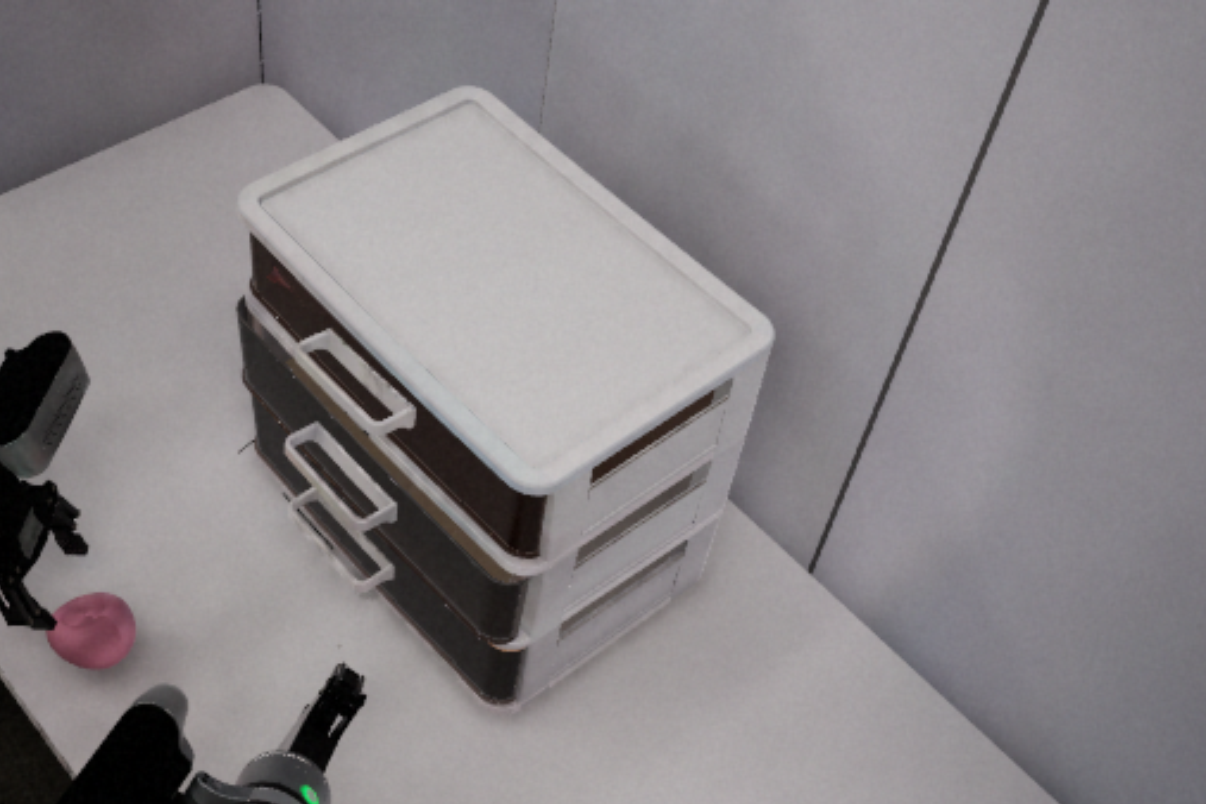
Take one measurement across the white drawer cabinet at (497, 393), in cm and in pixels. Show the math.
True span ≈ 46.6 cm
Edges: (266, 176), (696, 581)
Span in the image = √((696 - 266)² + (581 - 176)²) = 591 px
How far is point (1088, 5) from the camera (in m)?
0.880
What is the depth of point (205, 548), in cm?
131.1
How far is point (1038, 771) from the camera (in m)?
1.231
